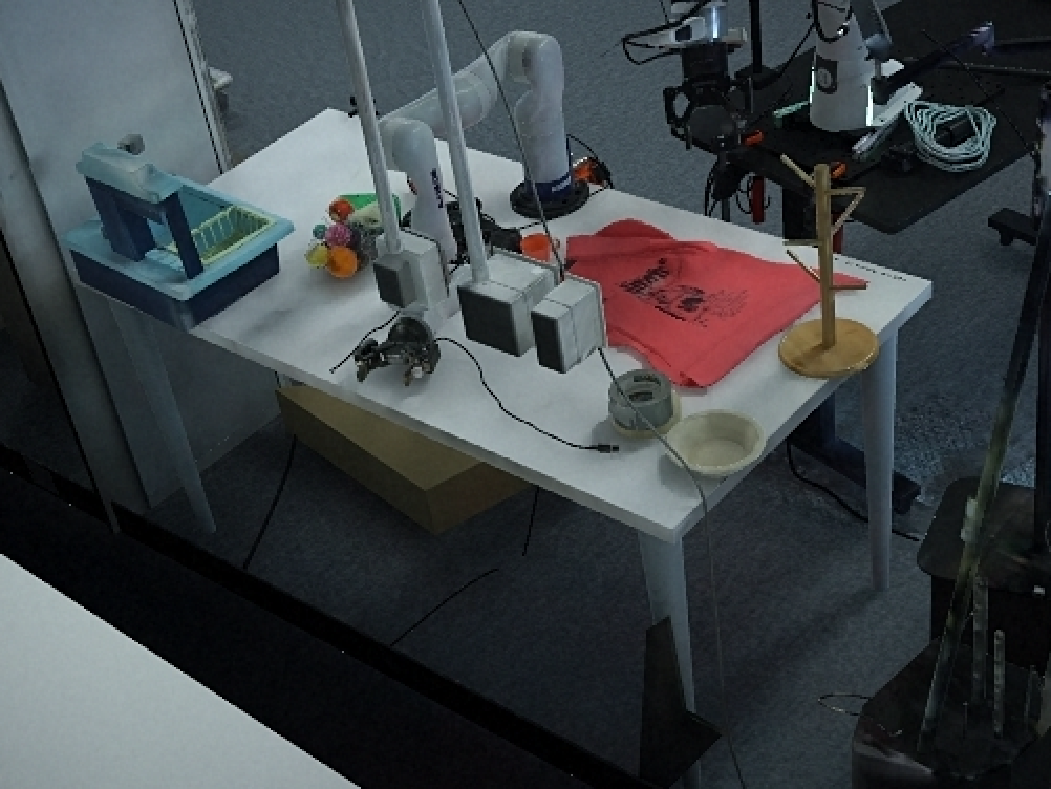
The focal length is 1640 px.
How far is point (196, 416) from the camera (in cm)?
394.9
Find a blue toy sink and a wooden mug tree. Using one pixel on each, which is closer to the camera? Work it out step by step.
Blue toy sink: pixel (131, 271), depth ≈ 315.6 cm
Wooden mug tree: pixel (808, 340), depth ≈ 278.5 cm
Depths: 278.5 < 315.6
Closer to the camera: wooden mug tree
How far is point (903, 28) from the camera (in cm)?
347.8
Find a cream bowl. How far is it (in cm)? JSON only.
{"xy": [728, 437], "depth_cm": 263.7}
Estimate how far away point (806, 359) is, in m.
2.746
